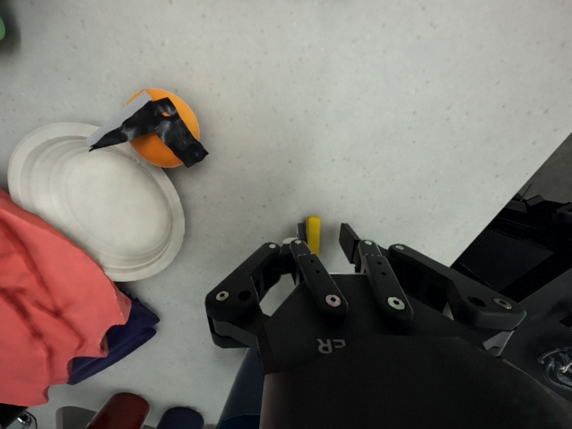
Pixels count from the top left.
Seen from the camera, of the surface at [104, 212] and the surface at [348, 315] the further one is the surface at [104, 212].
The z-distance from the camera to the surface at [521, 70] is 13.3 cm.
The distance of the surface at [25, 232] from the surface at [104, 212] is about 5.3 cm.
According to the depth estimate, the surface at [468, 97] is 13.9 cm from the camera.
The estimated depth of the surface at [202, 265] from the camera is 20.1 cm.
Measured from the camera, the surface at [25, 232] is 15.4 cm away.
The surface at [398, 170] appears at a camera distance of 16.0 cm.
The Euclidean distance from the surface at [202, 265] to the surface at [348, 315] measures 18.0 cm.
